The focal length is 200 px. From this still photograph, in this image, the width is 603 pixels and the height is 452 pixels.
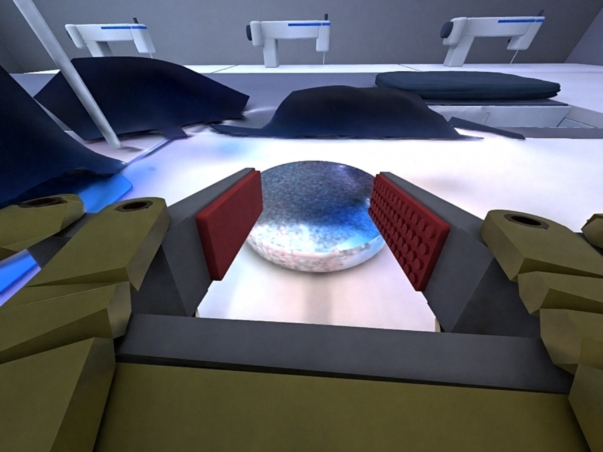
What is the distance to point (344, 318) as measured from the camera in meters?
0.128

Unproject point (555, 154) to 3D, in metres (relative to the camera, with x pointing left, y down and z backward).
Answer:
(-0.394, -0.111, -0.306)

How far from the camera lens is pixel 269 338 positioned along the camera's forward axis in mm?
21

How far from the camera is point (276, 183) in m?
0.208

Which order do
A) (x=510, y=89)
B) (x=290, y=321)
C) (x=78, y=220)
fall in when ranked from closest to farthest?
(x=78, y=220), (x=290, y=321), (x=510, y=89)

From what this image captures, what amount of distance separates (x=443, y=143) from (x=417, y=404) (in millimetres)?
434

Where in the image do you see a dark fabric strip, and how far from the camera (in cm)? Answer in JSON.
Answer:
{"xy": [474, 126], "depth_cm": 39.3}

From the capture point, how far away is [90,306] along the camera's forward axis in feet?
0.059

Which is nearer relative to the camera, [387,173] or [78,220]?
[78,220]

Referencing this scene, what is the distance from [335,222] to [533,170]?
0.316 metres

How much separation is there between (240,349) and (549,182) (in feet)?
1.298

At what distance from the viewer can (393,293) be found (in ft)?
0.461

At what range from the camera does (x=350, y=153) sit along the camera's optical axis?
316 mm

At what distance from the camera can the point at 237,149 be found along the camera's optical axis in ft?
1.082

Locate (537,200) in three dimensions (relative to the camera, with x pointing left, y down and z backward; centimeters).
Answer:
(-26.2, -2.8, -21.9)

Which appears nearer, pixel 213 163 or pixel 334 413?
pixel 334 413

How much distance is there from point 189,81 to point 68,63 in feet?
0.698

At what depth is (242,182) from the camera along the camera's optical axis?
0.078 metres
